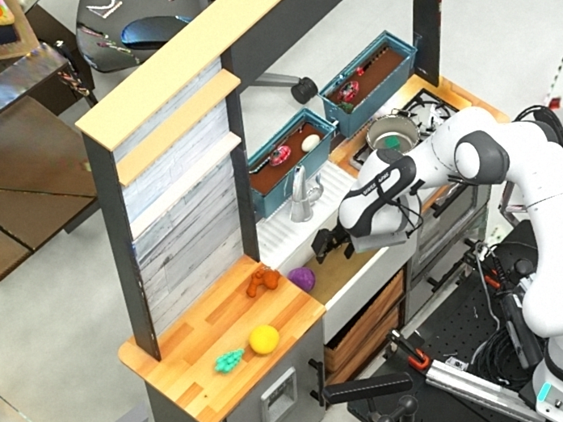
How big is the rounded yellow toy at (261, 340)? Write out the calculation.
Actual size ≈ 6.5 cm
Opposite edges: (253, 349), (274, 328)
Size in pixels = √((274 − 253)² + (349 − 328)²) = 30 px
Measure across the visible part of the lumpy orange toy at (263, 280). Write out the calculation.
Actual size ≈ 8.2 cm
Opposite edges: (247, 289), (279, 273)
Size in pixels = √((279 − 247)² + (289 − 273)²) = 36 px
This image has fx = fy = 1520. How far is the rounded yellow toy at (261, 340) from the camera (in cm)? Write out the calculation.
Depth = focal length × actual size ÷ size in pixels = 1520 × 6.5 ÷ 30 = 329.3 cm
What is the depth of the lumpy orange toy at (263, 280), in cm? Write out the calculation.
Depth = focal length × actual size ÷ size in pixels = 1520 × 8.2 ÷ 36 = 346.2 cm
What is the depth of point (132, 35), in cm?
380.1
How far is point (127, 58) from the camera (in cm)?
400.9
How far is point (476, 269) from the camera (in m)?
3.309
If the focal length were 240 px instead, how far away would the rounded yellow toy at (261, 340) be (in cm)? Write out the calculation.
Depth = focal length × actual size ÷ size in pixels = 240 × 6.5 ÷ 30 = 52.0 cm
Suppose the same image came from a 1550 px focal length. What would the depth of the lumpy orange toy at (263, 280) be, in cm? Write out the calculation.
Depth = focal length × actual size ÷ size in pixels = 1550 × 8.2 ÷ 36 = 353.1 cm
